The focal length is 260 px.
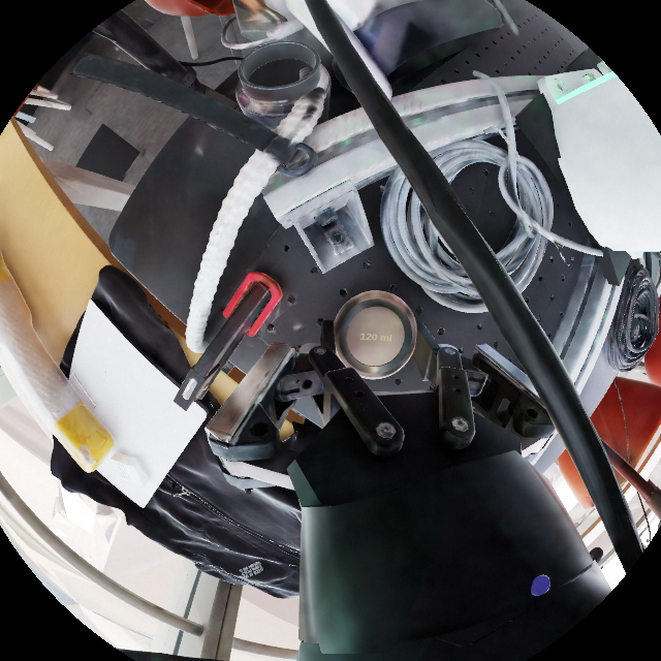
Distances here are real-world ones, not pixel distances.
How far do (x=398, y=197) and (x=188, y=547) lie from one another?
1.929ft

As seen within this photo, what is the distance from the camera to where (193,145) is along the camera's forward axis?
159 millimetres

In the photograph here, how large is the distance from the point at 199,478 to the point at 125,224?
31.8cm

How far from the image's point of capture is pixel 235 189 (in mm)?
117

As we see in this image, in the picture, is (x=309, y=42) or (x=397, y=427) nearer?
(x=397, y=427)

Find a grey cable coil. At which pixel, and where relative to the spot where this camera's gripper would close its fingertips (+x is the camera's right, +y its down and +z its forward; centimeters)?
(526,251), offset (11.7, -5.9, -2.1)

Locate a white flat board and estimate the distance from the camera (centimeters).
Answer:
(124,381), 24.1 centimeters

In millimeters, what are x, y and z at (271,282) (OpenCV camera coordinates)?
(-39, -31, 168)

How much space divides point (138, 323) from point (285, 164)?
22.7 cm

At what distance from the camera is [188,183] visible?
168 mm

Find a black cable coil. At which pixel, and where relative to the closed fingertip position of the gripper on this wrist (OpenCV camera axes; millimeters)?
(622, 347), offset (333, 20, 8)

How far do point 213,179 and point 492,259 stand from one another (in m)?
0.21

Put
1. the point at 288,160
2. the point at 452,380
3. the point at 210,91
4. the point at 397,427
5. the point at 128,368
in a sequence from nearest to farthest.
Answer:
the point at 397,427 → the point at 452,380 → the point at 288,160 → the point at 210,91 → the point at 128,368

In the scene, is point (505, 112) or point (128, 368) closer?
point (505, 112)

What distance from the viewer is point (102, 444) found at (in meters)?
0.23

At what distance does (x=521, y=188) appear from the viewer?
153 mm

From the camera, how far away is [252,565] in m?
0.33

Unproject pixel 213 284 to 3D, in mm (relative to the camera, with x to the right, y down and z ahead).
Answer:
(-71, -28, 148)

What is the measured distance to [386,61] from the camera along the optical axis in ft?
0.30

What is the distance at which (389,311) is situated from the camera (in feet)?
0.51
